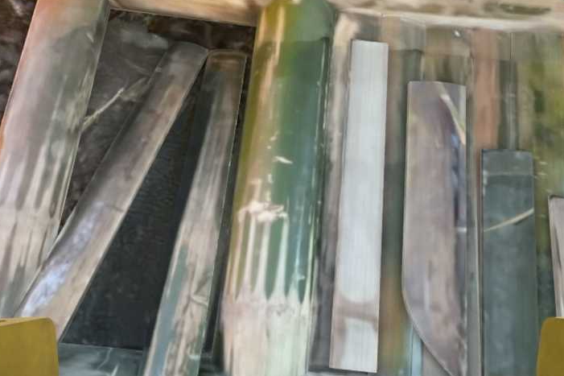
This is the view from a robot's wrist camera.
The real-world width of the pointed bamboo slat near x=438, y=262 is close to 57 mm.
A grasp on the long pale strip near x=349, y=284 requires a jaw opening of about 41 mm.
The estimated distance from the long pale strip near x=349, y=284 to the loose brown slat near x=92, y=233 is 241 mm.
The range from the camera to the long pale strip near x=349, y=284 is 438 mm.
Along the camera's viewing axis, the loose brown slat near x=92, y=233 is 463 mm out.
